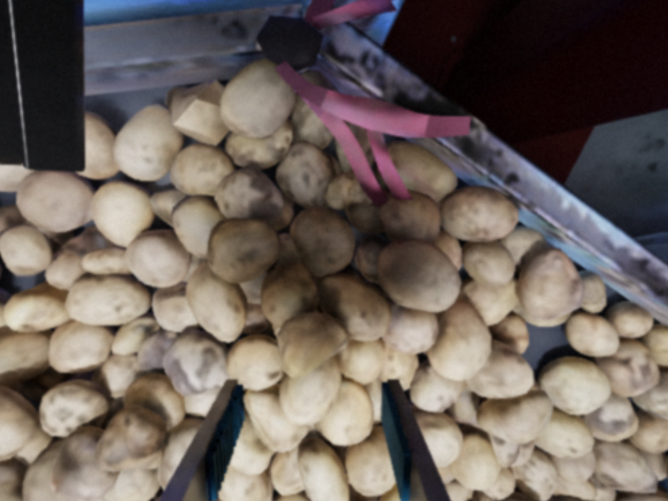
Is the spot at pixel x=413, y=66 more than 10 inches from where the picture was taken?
Yes.
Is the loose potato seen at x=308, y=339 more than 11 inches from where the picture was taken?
No.
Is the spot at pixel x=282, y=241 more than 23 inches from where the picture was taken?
No.
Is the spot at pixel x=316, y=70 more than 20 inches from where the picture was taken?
No.
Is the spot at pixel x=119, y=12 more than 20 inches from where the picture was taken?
No.
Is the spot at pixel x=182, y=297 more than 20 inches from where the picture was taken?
No.
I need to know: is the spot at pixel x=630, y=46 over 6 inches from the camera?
Yes.
